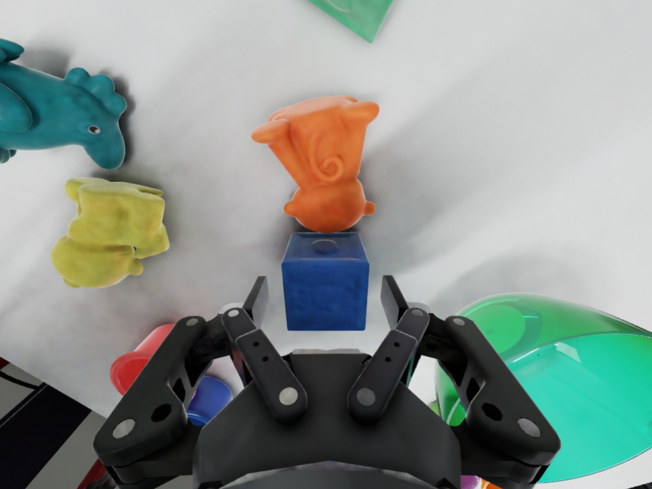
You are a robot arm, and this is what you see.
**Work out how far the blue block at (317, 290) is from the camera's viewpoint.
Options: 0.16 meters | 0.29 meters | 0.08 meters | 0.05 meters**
0.16 meters

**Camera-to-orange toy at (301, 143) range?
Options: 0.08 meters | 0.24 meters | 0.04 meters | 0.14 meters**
0.14 meters

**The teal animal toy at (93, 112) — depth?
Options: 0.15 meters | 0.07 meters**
0.15 meters

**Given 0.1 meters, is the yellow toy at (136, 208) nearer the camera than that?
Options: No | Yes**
No

